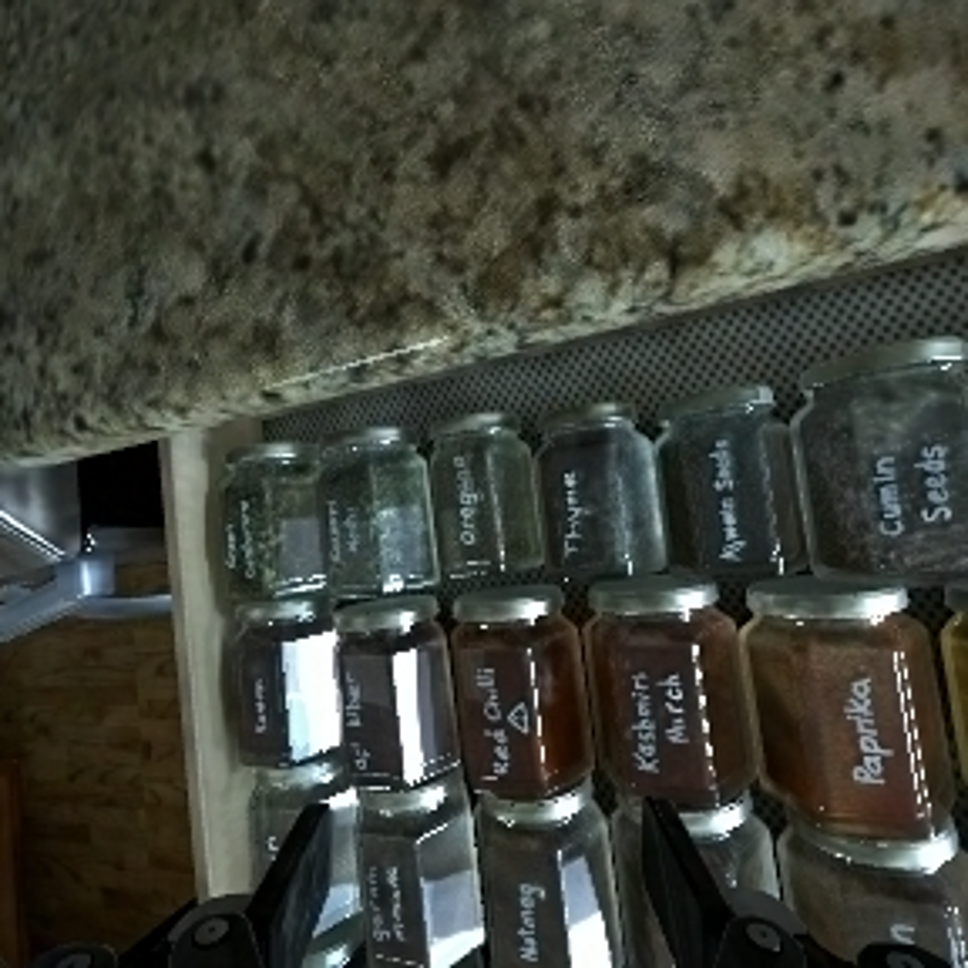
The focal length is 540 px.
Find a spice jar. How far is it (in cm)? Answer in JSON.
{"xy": [610, 502], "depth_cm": 26.8}
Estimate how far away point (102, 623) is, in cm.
160.8
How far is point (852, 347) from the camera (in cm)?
28.3
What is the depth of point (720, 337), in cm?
30.6
